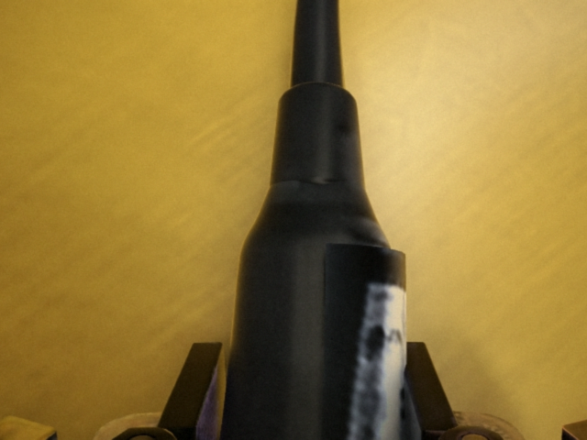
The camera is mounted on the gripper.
the spot at 44,142 ↔ the spot at 19,302 distance (meters) ... 0.046
depth to the spot at 44,142 (meters) ... 0.185
more distant of the spot at 207,415 / the spot at 19,302 ... spot at 19,302
viewer distance to the spot at 318,236 (meters) ... 0.128
camera-to-spot at 348,215 distance (meters) ... 0.131
the spot at 554,432 distance from the spot at 318,236 (meters) ... 0.090
the spot at 554,432 depth value (meters) ... 0.164
